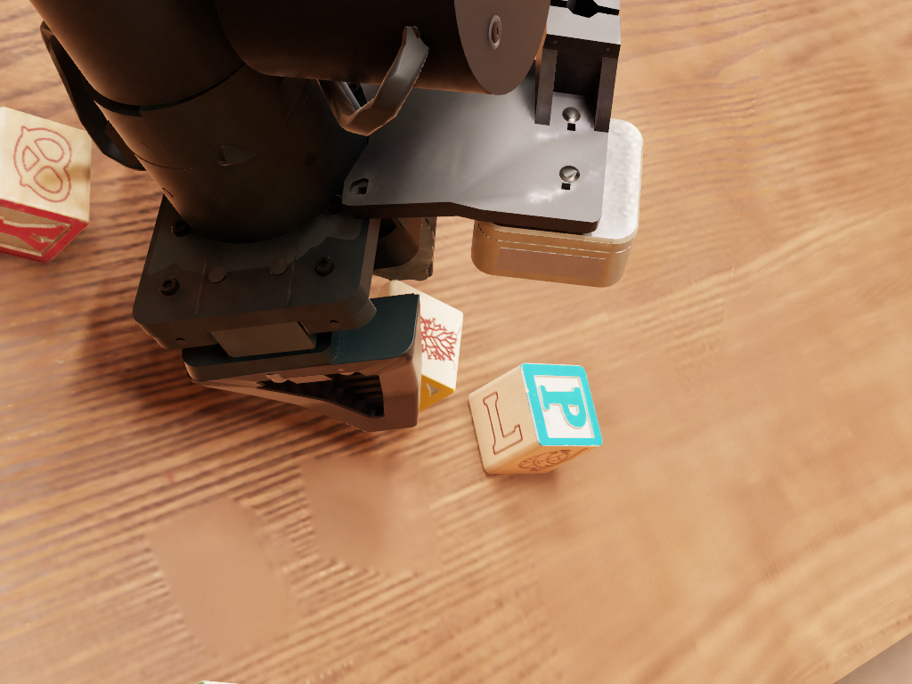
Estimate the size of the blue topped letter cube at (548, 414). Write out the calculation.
True size ≈ 4.2 cm
Edge pixels: (475, 432), (593, 403)
Size in pixels = √((593 - 475)² + (432 - 403)²) = 122 px
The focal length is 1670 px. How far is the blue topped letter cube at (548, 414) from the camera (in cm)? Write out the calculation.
Depth = focal length · true size / size in pixels = 1670 · 4.2 / 122 = 57.5 cm
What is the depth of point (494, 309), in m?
0.611
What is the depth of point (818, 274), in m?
0.746
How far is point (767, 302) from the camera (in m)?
0.714
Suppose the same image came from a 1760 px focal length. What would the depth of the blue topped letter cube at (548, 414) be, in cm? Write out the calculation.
Depth = focal length · true size / size in pixels = 1760 · 4.2 / 122 = 60.6 cm
